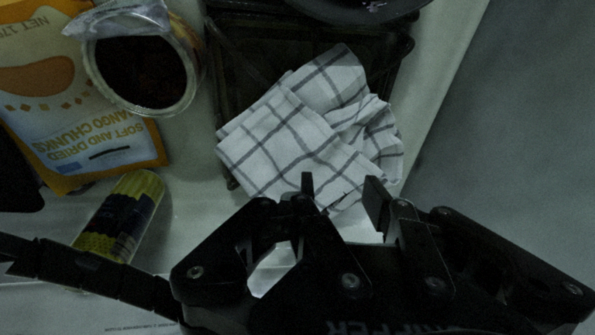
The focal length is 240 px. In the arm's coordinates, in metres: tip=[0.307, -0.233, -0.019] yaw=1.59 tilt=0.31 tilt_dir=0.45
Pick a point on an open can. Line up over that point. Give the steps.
Open can: at (188, 46)
Where the gripper would land: (318, 137)
Error right in the image ≈ -0.114 m
Error up in the image ≈ 0.066 m
Image right, in the arm's axes = (cos(yaw), sin(yaw)) = (cos(1.59), sin(1.59)) = (-0.019, 1.000)
Image up, in the arm's axes = (-sin(yaw), cos(yaw)) = (-1.000, -0.019)
Move = error right * image right + error up * image up = -0.114 * (-0.019, 1.000) + 0.066 * (-1.000, -0.019) = (-0.064, -0.115) m
Target = tip + move = (0.307, -0.233) + (-0.064, -0.115) = (0.243, -0.348) m
Length of the move = sqrt((-0.064)^2 + (-0.115)^2) = 0.132 m
Lined up to begin with (within 0.02 m)? 0.132 >= 0.02, so no
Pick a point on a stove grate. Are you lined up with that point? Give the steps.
Stove grate: at (217, 32)
Where the gripper would land: (318, 137)
Error right in the image ≈ -0.091 m
Error up in the image ≈ 0.075 m
Image right, in the arm's axes = (cos(yaw), sin(yaw)) = (cos(1.59), sin(1.59)) = (-0.019, 1.000)
Image up, in the arm's axes = (-sin(yaw), cos(yaw)) = (-1.000, -0.019)
Move = error right * image right + error up * image up = -0.091 * (-0.019, 1.000) + 0.075 * (-1.000, -0.019) = (-0.073, -0.092) m
Target = tip + move = (0.307, -0.233) + (-0.073, -0.092) = (0.234, -0.325) m
Length of the move = sqrt((-0.073)^2 + (-0.092)^2) = 0.117 m
Lined up (within 0.02 m)? 0.117 >= 0.02, so no
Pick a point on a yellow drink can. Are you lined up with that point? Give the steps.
Yellow drink can: at (134, 205)
Where the gripper would land: (318, 137)
Error right in the image ≈ -0.206 m
Error up in the image ≈ -0.105 m
Image right, in the arm's axes = (cos(yaw), sin(yaw)) = (cos(1.59), sin(1.59)) = (-0.019, 1.000)
Image up, in the arm's axes = (-sin(yaw), cos(yaw)) = (-1.000, -0.019)
Move = error right * image right + error up * image up = -0.206 * (-0.019, 1.000) + (-0.105) * (-1.000, -0.019) = (0.109, -0.204) m
Target = tip + move = (0.307, -0.233) + (0.109, -0.204) = (0.416, -0.437) m
Length of the move = sqrt(0.109^2 + (-0.204)^2) = 0.231 m
Lined up (within 0.02 m)? 0.231 >= 0.02, so no
